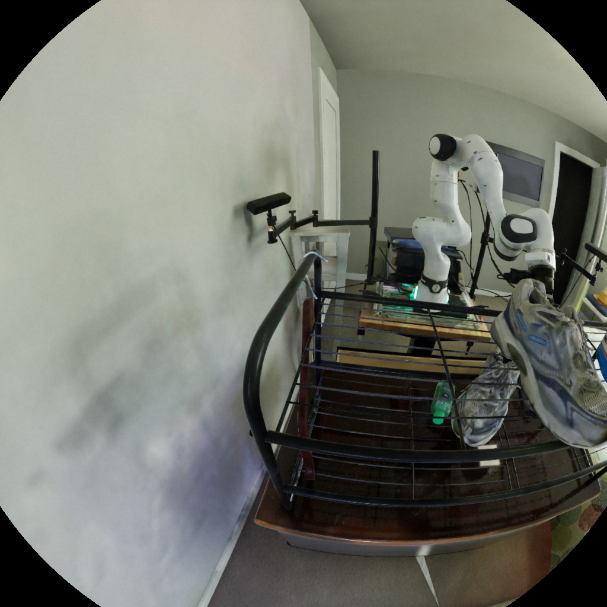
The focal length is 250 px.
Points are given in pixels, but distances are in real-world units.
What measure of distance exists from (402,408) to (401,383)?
91mm

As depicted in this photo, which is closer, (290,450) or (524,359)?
(524,359)

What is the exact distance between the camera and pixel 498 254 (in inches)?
23.85

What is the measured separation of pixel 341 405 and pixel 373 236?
0.870 metres

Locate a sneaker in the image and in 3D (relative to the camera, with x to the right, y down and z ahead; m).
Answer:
(547, 342), at (0.294, 0.048, 0.199)

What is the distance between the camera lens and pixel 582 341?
0.165 metres

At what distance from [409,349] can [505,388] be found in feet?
2.469

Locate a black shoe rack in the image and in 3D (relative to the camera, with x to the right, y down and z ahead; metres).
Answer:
[249, 409], at (-0.042, 0.084, 0.184)

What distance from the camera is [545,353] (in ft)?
0.655

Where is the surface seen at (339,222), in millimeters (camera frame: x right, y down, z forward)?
(168, -378, 1127)

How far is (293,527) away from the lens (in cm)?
34.0

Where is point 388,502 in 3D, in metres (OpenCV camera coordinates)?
(0.122, 0.286, 0.266)

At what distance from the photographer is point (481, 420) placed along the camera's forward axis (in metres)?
0.322

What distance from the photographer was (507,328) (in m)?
0.281

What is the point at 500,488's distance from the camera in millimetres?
329

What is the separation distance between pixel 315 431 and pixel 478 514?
436mm

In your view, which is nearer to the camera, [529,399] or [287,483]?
[529,399]

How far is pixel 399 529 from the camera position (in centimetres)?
31.7
